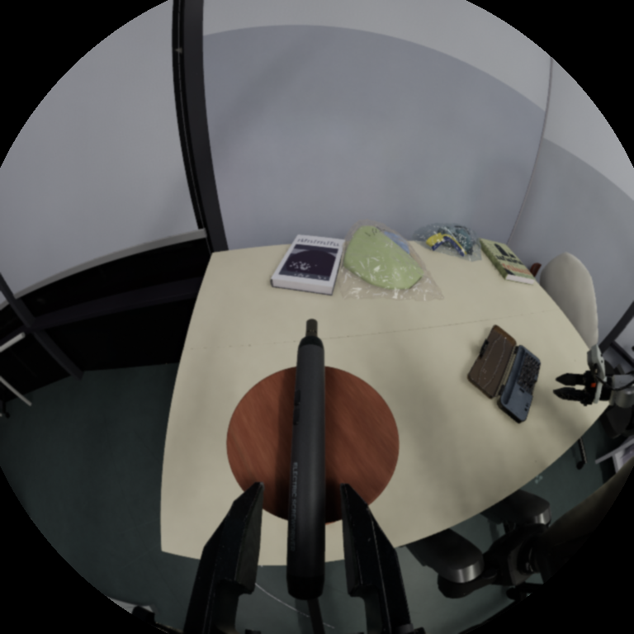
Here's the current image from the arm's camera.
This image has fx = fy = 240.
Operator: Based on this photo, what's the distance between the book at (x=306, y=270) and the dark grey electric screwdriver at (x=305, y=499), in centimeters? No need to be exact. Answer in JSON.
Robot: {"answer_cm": 55}
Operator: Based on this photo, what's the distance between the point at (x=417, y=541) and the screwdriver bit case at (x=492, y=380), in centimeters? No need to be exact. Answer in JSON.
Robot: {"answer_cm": 40}
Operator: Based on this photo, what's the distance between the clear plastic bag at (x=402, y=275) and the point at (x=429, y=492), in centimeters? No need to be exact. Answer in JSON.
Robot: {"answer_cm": 48}
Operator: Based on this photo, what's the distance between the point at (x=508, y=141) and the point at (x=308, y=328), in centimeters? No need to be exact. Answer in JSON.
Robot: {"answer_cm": 113}
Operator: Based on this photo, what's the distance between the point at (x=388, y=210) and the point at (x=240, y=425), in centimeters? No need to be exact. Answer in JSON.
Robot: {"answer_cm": 86}
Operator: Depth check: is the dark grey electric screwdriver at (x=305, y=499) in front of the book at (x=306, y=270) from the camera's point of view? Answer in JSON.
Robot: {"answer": true}
